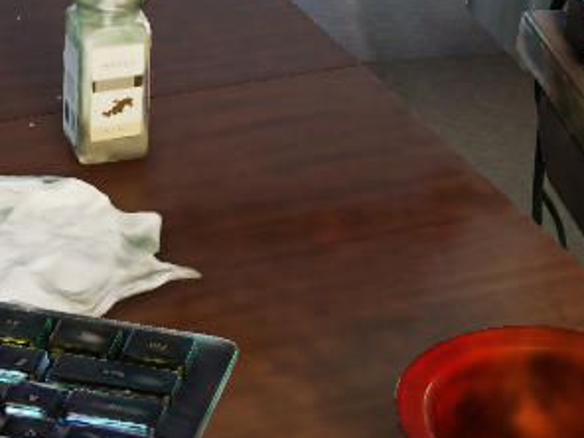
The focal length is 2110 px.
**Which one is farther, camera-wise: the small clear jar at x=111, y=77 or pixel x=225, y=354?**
small clear jar at x=111, y=77

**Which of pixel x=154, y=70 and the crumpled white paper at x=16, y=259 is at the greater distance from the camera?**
pixel x=154, y=70

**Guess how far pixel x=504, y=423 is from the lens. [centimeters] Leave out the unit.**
101.3

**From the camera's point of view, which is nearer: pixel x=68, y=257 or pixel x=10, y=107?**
pixel x=68, y=257

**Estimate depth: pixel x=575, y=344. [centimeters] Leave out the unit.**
101.0

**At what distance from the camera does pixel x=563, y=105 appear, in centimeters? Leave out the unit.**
140.9

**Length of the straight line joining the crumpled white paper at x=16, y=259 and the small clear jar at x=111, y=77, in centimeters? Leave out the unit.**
14.2

